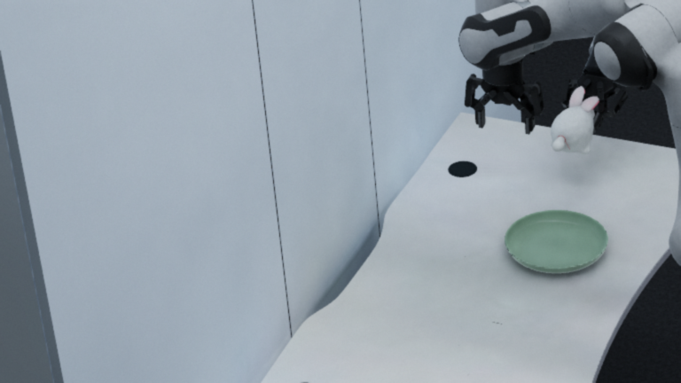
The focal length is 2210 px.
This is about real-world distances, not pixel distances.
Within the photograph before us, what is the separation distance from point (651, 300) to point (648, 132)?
30.34 inches

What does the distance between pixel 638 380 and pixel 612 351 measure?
5.01 inches

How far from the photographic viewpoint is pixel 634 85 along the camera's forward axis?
3545 mm

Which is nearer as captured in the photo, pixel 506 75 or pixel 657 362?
pixel 506 75

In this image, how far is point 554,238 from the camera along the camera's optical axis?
14.297ft

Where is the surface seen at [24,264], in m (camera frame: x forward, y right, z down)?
(3.302, -0.472, 0.109)

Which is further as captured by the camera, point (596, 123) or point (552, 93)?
point (552, 93)

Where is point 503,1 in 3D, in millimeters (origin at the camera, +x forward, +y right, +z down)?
(3939, 290, -339)

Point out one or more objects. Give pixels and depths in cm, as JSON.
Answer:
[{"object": "white rabbit doll", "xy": [567, 138], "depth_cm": 439.6}, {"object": "green plate", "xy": [578, 245], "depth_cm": 433.1}]

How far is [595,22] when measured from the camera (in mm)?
3636

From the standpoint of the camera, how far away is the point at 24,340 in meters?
3.40

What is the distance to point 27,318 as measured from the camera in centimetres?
336.5

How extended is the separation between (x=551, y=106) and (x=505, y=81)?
2.20 m

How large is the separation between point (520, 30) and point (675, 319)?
1.78 m

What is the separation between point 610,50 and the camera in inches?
138.59

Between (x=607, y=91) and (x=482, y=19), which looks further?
(x=607, y=91)

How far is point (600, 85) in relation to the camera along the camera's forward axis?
4474 mm

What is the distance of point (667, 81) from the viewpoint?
3.52 m
